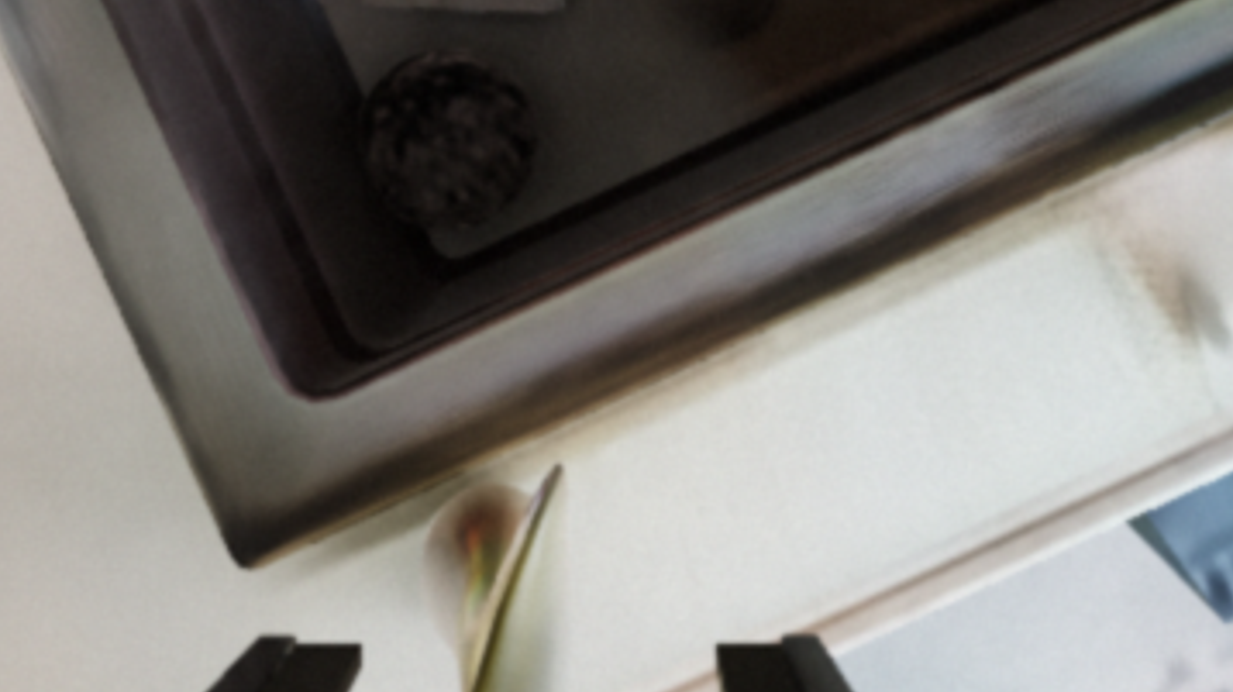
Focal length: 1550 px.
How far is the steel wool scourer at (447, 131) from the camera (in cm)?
54.8
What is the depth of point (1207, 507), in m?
0.404
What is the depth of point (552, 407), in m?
0.349
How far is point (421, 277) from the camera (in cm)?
54.1
